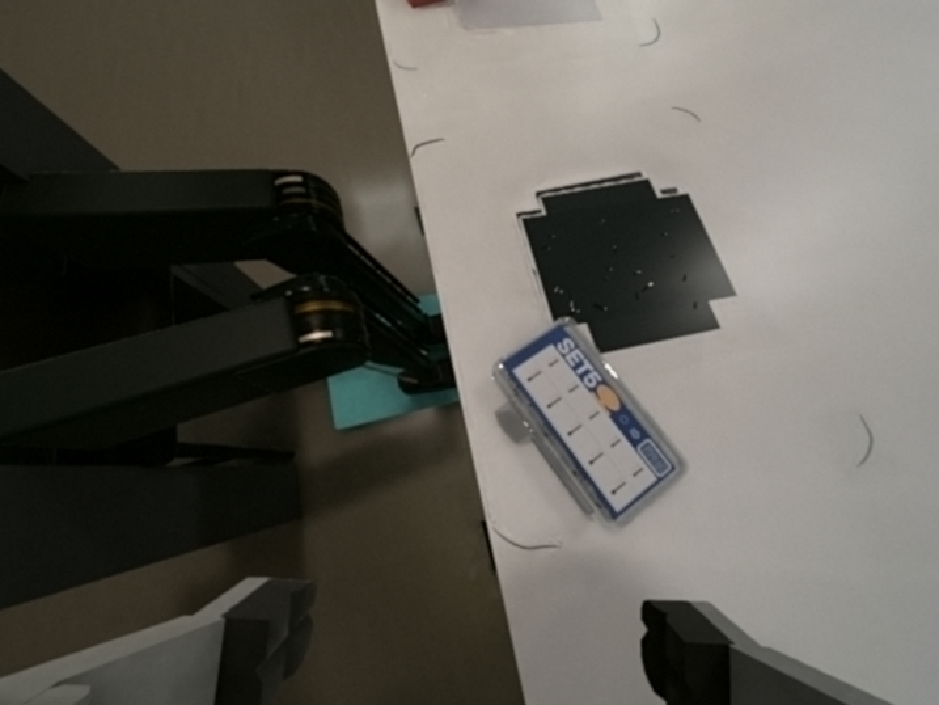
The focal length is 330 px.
gripper pushed 10 inches where it points... still short of pixel (664, 316)?
=> No
Given the gripper's current pointing direction, how far ahead of the fingertips is pixel (500, 540)? Report lengths in inches. Tell me briefly.
=> Around 5.2 inches forward.
Advance the TCP 3 inches along its approach direction: would it remain short of pixel (734, 181)?
=> Yes
You're looking through the wrist camera. How would you move to aim straight at pixel (734, 181)? Report lengths in inches. Tell me briefly.
=> 8.9 inches to the right and 10.1 inches up.
Shift the hand to face pixel (664, 316): how much over and up or down? Report lengths in inches. Tell me briefly.
=> I'd say 5.6 inches to the right and 4.8 inches up.
How far left/right must the TCP travel to sit in line with pixel (500, 540)? Report lengths in inches. Tell me briefly.
=> Probably 0.4 inches to the right.
